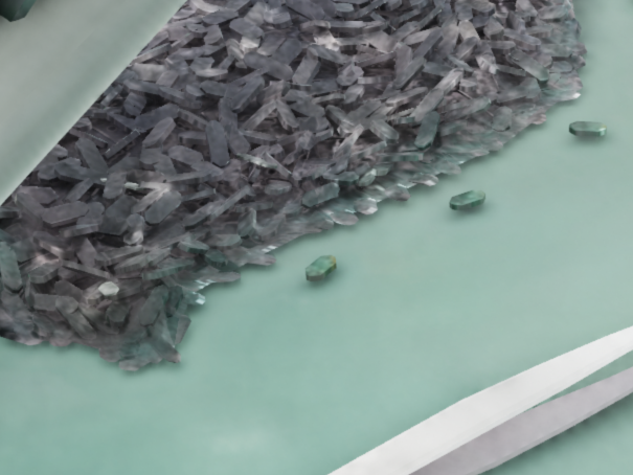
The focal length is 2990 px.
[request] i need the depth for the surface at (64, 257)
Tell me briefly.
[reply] I'd estimate 52cm.
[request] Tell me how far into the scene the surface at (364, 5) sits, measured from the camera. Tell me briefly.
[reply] It's 59cm away.
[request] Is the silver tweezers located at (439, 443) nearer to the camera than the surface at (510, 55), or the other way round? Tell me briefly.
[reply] The silver tweezers located at (439, 443) sit closer.
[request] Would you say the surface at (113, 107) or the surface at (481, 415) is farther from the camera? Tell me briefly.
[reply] The surface at (113, 107) is the more distant one.
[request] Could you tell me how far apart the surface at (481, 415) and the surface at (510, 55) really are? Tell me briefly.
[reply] 13cm or so.
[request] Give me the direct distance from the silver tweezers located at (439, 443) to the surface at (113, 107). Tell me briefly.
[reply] About 12cm apart.
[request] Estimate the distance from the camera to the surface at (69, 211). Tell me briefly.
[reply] 53cm or so.
